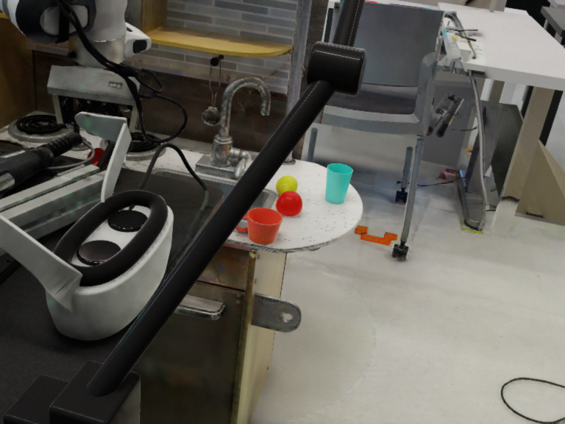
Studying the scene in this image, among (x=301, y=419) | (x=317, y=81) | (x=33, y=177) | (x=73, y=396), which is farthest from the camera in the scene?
(x=301, y=419)

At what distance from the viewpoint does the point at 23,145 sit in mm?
1237

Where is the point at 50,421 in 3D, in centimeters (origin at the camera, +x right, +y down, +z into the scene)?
(-16.1, 14.5, 43.9)

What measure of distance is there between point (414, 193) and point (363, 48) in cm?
52.1

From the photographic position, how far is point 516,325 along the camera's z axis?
190.8cm

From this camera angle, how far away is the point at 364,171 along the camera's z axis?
283.6 centimetres

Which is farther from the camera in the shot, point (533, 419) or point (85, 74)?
point (533, 419)

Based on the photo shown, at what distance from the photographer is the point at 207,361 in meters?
1.160

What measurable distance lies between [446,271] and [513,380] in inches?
20.91

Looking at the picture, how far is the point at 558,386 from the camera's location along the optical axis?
1.680 metres

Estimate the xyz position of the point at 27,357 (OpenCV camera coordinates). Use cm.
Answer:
(-22.0, 12.6, 54.7)

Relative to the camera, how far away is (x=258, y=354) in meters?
1.332

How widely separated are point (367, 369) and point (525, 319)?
610 mm

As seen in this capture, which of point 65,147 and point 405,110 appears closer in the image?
point 65,147

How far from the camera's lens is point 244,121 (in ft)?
4.451

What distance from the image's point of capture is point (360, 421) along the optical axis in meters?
1.484

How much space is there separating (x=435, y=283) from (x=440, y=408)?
58.3cm
